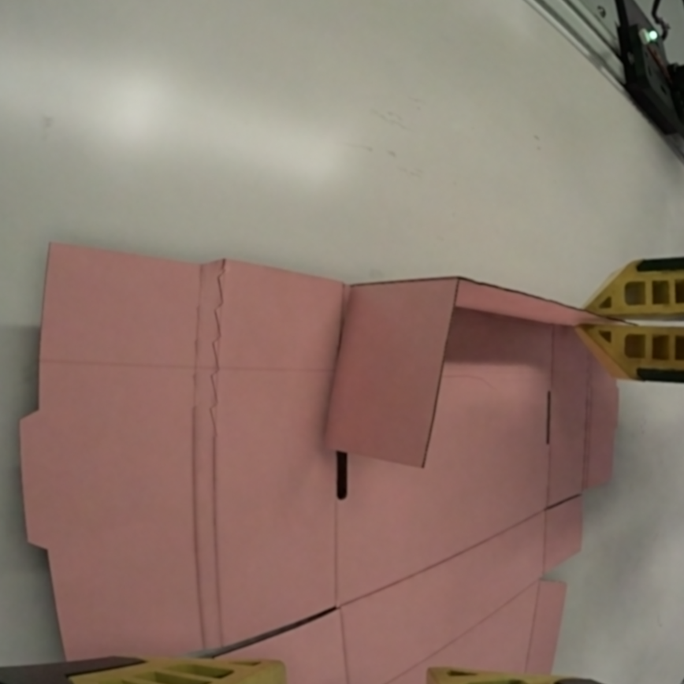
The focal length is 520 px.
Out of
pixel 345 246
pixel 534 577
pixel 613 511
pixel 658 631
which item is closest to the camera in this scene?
pixel 345 246

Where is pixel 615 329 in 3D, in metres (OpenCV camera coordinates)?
(0.121, -0.005, 0.206)

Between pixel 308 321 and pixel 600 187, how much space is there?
260mm

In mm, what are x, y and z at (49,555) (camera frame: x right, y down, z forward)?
(-62, 44, 90)

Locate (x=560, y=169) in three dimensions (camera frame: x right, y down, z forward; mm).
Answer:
(125, -100, 267)

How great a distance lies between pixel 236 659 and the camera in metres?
0.092

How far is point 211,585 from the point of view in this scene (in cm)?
11.5

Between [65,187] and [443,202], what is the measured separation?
14.4 centimetres

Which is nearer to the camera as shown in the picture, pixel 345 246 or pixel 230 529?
pixel 230 529

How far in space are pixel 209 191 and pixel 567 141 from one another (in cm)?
23.2

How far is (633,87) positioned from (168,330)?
1.436ft

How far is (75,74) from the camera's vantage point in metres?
0.116

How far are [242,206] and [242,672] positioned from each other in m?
0.122

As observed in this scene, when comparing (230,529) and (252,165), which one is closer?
(230,529)

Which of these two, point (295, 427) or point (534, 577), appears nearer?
point (295, 427)

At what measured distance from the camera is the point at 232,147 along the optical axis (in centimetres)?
14.6

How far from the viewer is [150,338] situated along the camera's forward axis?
0.106 metres

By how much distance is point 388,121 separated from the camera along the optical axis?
0.185 metres

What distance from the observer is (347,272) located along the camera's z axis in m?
0.173

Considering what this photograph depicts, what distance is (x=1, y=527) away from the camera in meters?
0.105

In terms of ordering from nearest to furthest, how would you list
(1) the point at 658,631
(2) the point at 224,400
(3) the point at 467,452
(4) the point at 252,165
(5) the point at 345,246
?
(2) the point at 224,400 → (4) the point at 252,165 → (5) the point at 345,246 → (3) the point at 467,452 → (1) the point at 658,631

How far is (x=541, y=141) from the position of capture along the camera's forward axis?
0.836 ft

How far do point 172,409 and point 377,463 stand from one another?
0.237 feet
